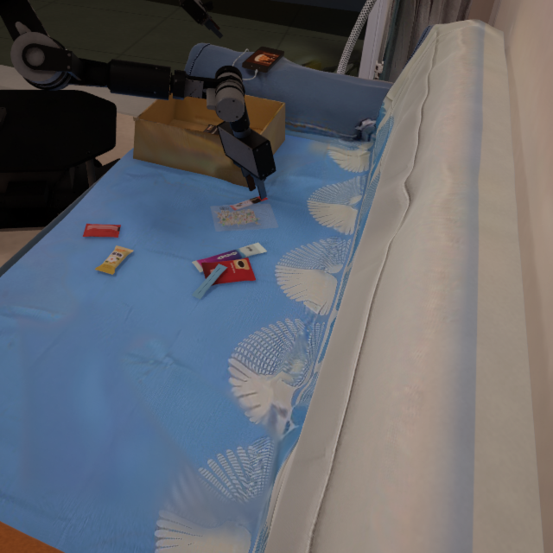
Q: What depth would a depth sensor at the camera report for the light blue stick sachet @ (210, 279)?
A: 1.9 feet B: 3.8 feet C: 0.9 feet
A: B
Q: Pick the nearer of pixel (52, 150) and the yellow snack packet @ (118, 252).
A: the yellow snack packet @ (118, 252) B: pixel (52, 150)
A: A
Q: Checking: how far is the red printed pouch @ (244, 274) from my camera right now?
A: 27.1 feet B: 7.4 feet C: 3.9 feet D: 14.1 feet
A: C
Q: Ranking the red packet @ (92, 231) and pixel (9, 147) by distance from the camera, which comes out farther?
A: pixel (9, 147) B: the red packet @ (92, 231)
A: A
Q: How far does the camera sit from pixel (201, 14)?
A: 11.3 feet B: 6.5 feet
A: B
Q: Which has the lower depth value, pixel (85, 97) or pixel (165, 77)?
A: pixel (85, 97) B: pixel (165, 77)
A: B
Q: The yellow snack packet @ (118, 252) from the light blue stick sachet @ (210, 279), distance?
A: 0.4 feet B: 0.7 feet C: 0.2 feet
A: B
